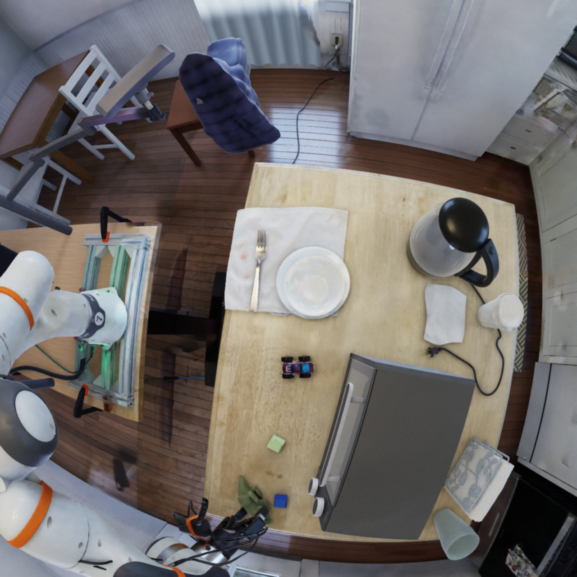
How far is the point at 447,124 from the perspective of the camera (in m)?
1.356

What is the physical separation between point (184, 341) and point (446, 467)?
1.534 m

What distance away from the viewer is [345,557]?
1.331 meters

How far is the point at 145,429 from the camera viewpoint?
5.237 feet

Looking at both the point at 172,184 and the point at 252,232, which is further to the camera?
the point at 172,184

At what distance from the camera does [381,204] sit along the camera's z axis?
0.719 meters

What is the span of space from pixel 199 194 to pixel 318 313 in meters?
1.464

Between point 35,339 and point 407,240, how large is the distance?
88.1 cm

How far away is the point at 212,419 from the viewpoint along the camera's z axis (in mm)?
684

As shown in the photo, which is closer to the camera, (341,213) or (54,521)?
(54,521)

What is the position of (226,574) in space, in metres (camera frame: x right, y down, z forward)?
(-0.110, 0.503, 0.333)

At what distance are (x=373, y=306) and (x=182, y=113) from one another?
1.482m

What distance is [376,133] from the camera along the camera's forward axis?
1.620 meters

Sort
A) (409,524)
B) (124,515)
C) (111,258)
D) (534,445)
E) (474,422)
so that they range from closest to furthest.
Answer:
(409,524) < (474,422) < (111,258) < (534,445) < (124,515)

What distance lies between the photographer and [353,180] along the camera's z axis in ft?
2.417

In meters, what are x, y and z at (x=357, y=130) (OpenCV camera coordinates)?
(0.436, -0.994, 1.635)

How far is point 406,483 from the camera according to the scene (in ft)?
1.395
